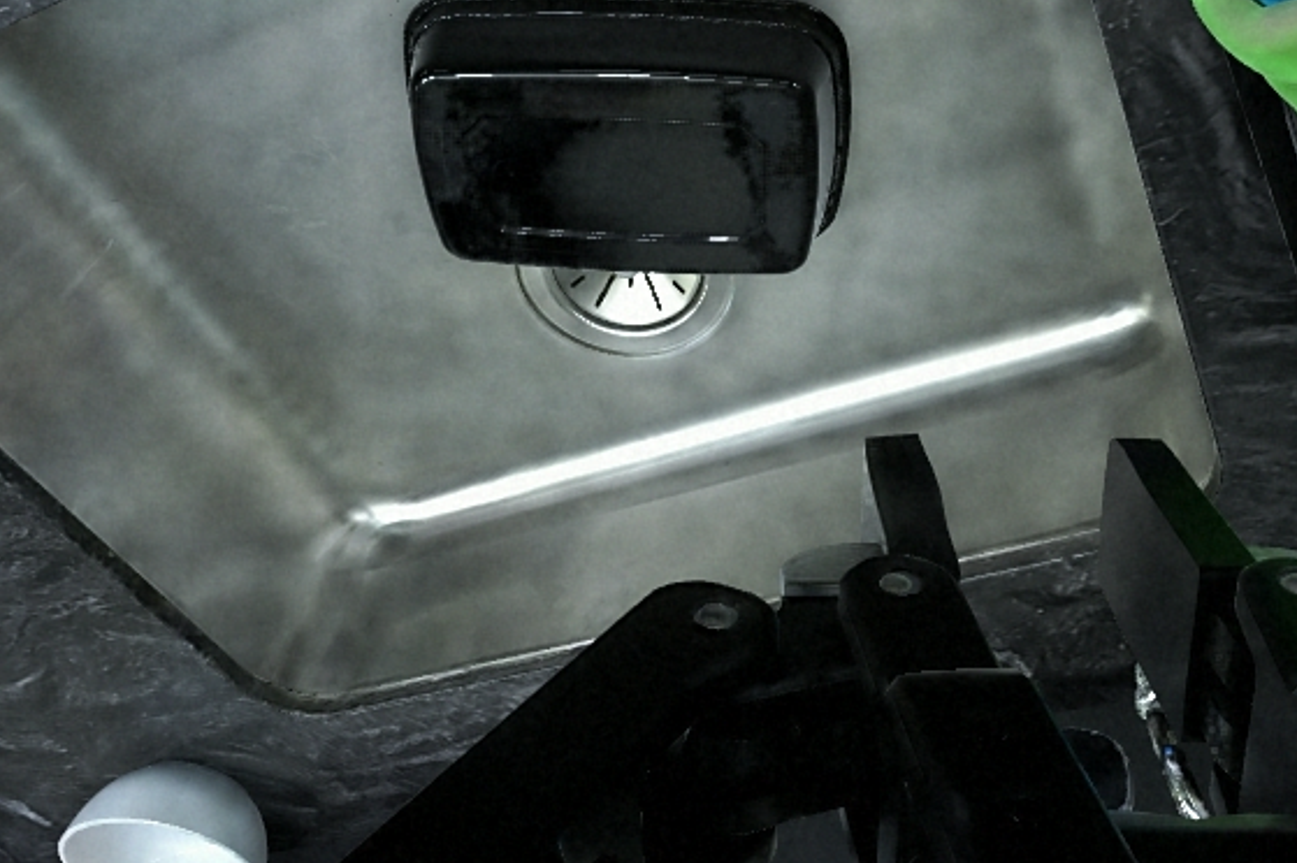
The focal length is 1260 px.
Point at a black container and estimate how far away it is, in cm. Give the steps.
Pixel: (697, 131)
Endpoints: (413, 132), (850, 132)
Size in pixels = 850 - 413 = 437 px
Real size ~ 20.3 cm
Depth = focal length * real size / size in pixels = 1260 * 20.3 / 437 = 58.5 cm
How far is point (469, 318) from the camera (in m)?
0.705
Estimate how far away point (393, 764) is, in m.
0.738
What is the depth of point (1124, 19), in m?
0.408
